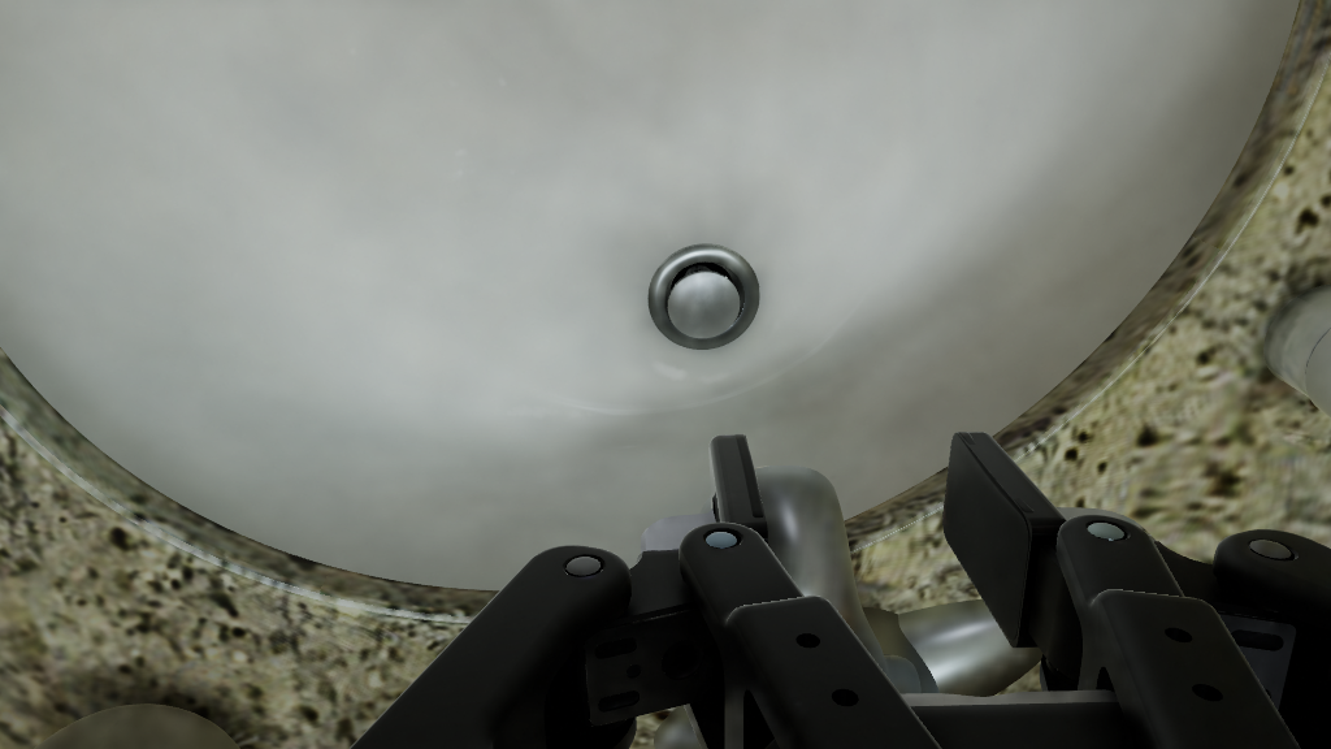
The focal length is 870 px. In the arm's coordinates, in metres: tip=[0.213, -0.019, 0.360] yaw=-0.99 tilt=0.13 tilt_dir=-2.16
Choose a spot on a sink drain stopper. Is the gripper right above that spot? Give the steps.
Sink drain stopper: at (696, 312)
Spot straight below the gripper: (706, 170)
Gap right in the picture ≈ -0.005 m
Gap up in the picture ≈ -0.068 m
Picture right, in the arm's axes = (cos(yaw), sin(yaw)) = (cos(-0.99), sin(-0.99)) = (0.549, -0.836)
Picture up, in the arm's axes = (-sin(yaw), cos(yaw)) = (0.836, 0.549)
Move = gap right × picture right + gap up × picture up = -0.005 × (0.549, -0.836) + (-0.068) × (0.836, 0.549) = (-0.060, -0.033) m
Target = tip + move = (0.213, -0.019) + (-0.060, -0.033) = (0.153, -0.052) m
Distance to move = √((-0.060)² + (-0.033)²) = 0.068 m
Lined up (within 0.02 m)? 0.068 ≥ 0.02, so no
